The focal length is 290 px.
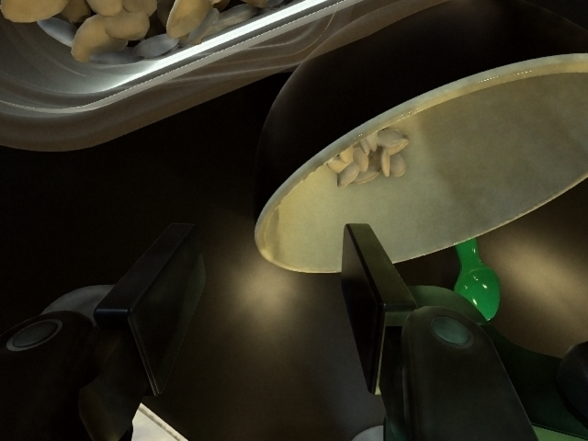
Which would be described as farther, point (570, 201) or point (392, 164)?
point (570, 201)

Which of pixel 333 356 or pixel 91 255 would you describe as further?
pixel 333 356

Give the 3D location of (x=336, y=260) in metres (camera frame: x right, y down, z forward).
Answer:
(0.021, 0.019, 0.139)

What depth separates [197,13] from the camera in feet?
0.272

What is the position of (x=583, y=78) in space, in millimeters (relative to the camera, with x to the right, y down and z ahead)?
(72, -35, 71)

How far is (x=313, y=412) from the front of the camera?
0.849ft

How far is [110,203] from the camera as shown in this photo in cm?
14.7

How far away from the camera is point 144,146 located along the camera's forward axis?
13.7 centimetres

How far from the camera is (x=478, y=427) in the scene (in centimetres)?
2.8

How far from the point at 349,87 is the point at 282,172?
22 mm

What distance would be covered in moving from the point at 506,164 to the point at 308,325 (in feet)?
0.508

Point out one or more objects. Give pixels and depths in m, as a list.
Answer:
- seed (370,172): 0.144 m

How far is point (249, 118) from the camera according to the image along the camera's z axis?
0.139 meters

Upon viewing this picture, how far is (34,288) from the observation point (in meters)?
0.161

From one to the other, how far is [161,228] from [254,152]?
66 mm

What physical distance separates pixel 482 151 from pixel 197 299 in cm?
12.6

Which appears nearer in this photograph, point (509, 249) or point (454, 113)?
point (454, 113)

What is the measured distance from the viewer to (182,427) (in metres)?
0.239
